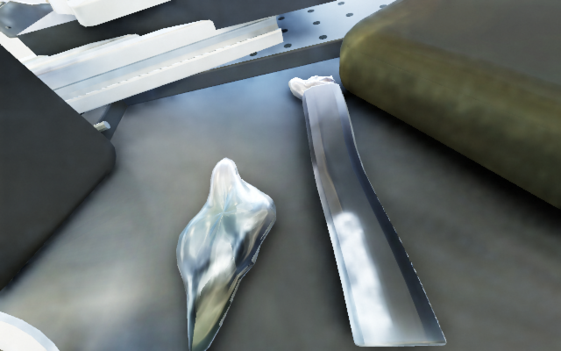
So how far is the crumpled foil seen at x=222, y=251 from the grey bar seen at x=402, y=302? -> Best guess: 5.9 centimeters.
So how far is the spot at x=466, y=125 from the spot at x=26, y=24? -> Best guess: 46.1 centimeters.
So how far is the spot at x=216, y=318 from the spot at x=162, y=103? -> Best guess: 15.6 centimeters.
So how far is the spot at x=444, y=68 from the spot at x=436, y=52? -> Best guess: 0.9 centimeters.
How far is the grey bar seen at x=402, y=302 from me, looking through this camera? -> Roughly 5.7 centimeters from the viewpoint.
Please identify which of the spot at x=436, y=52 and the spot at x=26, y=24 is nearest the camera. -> The closer one is the spot at x=436, y=52.
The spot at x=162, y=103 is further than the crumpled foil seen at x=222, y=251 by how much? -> by 8.8 centimeters
